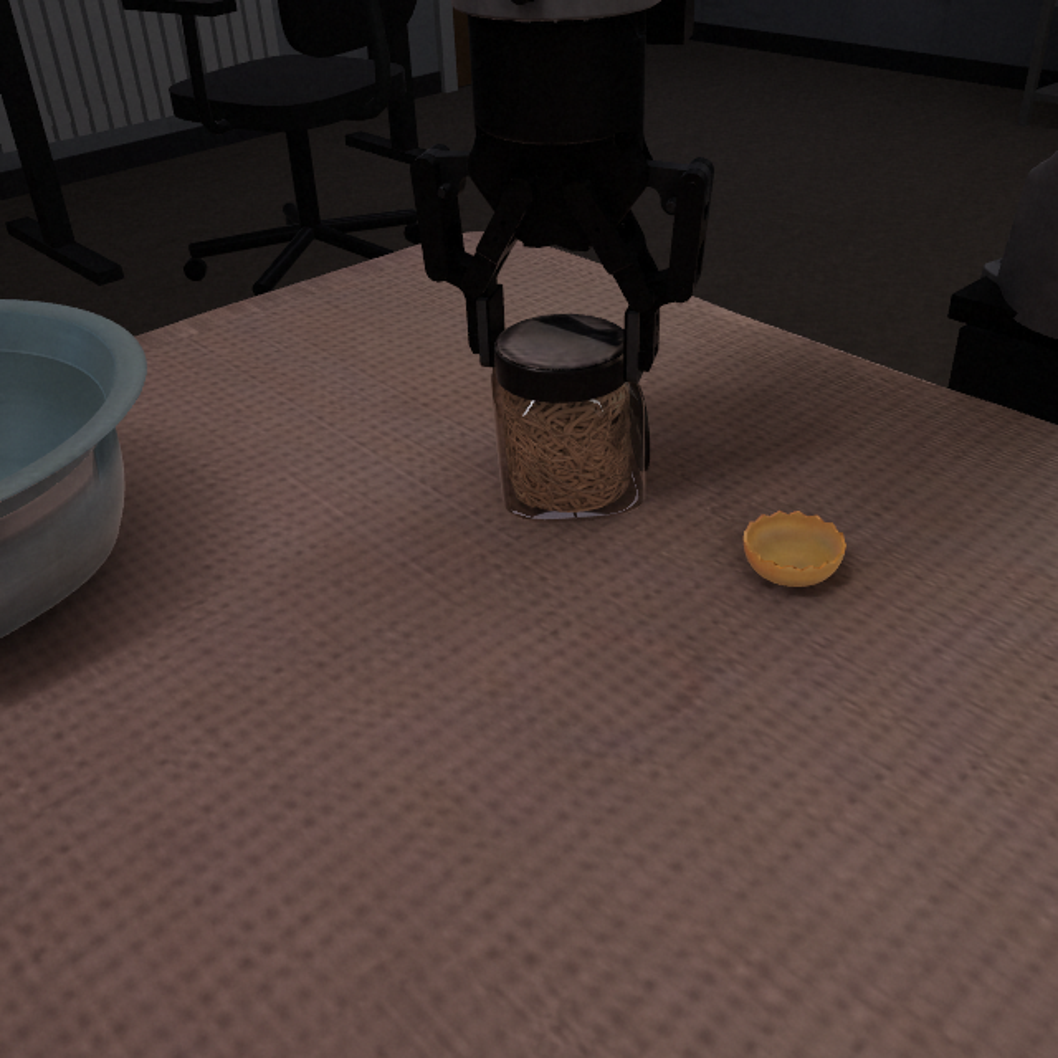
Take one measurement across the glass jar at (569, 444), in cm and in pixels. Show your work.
Physical size ≈ 7.8 cm
Opposite edges: (495, 444), (649, 444)
Apparent size = 649 - 495 = 154 px
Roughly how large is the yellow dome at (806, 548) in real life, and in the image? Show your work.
Physical size ≈ 4.9 cm
Opposite edges: (743, 548), (844, 548)
Apparent size = 844 - 743 = 101 px
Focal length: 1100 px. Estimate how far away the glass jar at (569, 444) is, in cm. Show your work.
Depth = focal length × physical size / apparent size = 1100 × 7.8 / 154 = 55.7 cm
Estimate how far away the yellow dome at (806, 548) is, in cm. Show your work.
Depth = focal length × physical size / apparent size = 1100 × 4.9 / 101 = 53.4 cm
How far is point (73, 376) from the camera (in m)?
0.580
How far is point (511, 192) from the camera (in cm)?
49.1
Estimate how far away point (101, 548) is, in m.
0.529
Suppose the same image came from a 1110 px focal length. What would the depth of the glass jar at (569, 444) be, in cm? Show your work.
Depth = focal length × physical size / apparent size = 1110 × 7.8 / 154 = 56.2 cm
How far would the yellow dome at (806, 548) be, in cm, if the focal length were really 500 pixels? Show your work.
Depth = focal length × physical size / apparent size = 500 × 4.9 / 101 = 24.3 cm
